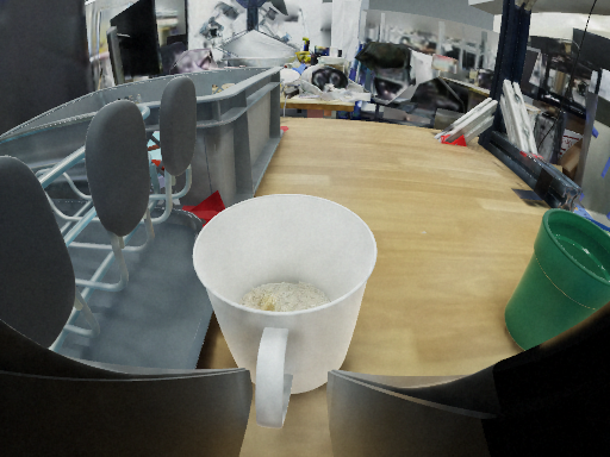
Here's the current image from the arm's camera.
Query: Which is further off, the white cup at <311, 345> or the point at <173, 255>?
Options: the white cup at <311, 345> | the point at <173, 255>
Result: the point at <173, 255>
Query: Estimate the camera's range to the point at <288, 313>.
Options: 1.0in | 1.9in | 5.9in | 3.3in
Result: 3.3in
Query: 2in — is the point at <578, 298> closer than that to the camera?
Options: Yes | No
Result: No
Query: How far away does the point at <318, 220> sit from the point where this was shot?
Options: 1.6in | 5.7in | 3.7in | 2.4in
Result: 5.7in
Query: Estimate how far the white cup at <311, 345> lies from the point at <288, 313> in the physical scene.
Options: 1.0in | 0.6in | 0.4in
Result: 1.0in
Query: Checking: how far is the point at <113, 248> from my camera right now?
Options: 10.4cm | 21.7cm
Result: 10.4cm
